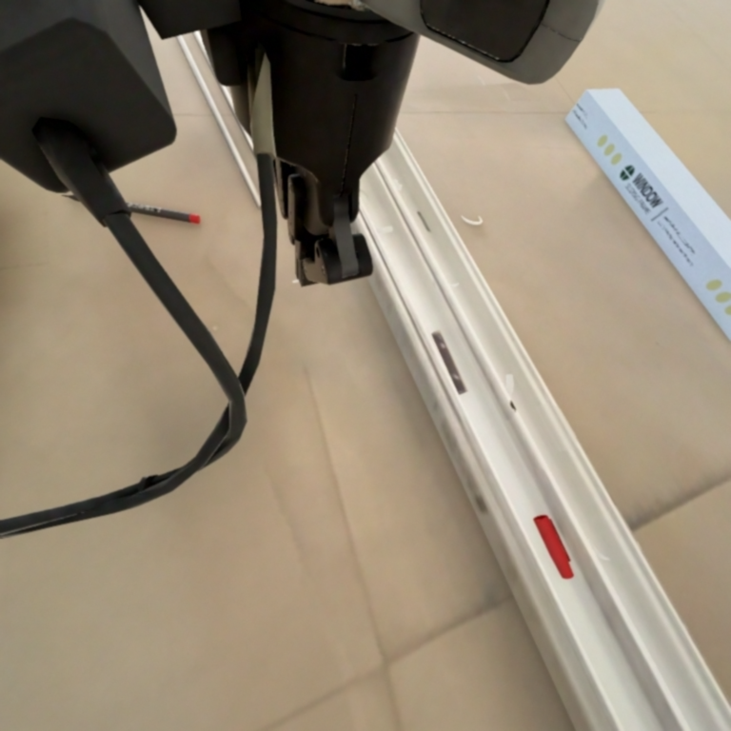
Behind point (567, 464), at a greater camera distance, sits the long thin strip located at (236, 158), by 8.9 cm.
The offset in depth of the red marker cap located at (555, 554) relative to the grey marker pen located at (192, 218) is -8.3 cm.
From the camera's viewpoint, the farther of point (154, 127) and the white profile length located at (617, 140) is the white profile length located at (617, 140).
